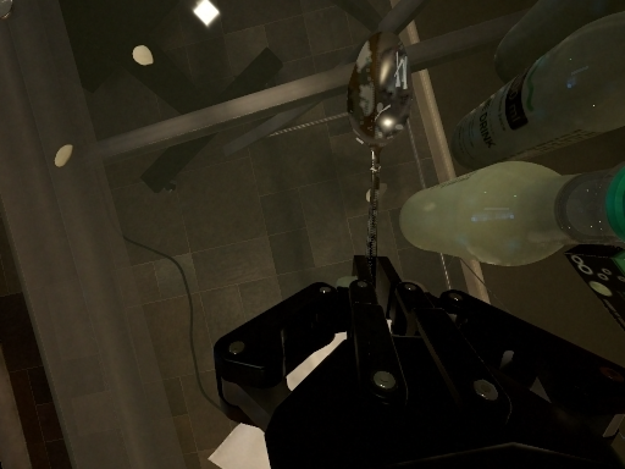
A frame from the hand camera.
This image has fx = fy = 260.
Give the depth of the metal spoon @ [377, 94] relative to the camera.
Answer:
Estimated at 0.179 metres.
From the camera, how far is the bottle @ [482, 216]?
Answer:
0.108 metres from the camera.
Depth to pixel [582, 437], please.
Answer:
I'd say 0.061 metres.
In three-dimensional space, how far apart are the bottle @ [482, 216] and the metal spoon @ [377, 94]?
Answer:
Somewhere around 0.117 metres.
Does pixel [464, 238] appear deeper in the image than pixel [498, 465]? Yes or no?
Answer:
yes
